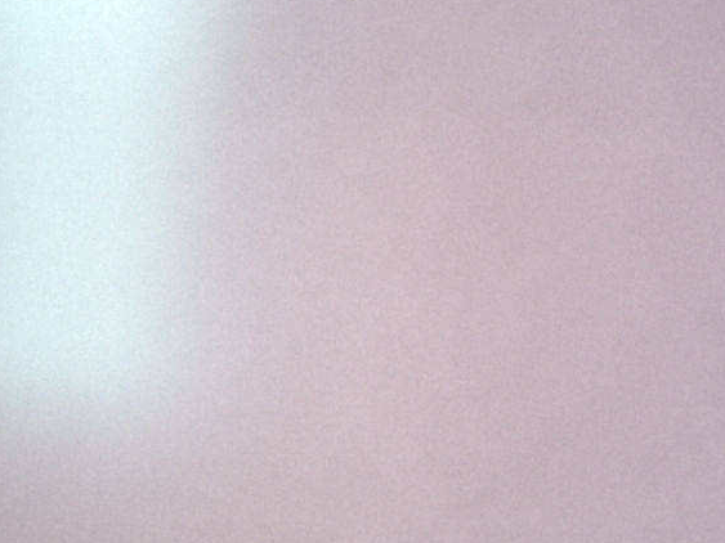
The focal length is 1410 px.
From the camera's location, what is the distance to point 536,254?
0.202 metres

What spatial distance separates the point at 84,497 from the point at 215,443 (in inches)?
0.79

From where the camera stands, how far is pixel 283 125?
20.5 cm

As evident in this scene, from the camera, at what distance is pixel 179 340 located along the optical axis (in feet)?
0.667

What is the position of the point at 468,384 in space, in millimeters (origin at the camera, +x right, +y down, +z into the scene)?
(15, 16, 200)

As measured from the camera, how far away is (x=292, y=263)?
0.203 m

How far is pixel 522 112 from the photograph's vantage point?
20.3 centimetres

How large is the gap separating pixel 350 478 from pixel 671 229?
5.8 cm

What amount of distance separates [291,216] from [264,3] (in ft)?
0.103

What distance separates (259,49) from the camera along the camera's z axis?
0.206m

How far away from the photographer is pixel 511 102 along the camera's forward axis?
204 millimetres

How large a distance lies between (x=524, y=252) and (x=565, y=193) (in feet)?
0.034

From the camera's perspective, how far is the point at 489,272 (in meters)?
0.202

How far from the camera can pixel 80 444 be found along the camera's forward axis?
203mm

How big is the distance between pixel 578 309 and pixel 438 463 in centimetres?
3.0

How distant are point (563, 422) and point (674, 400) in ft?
0.053

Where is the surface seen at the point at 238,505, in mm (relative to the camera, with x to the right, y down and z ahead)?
(-17, 33, 201)

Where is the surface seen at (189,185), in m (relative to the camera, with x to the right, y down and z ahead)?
(-0.025, -0.012, 0.205)
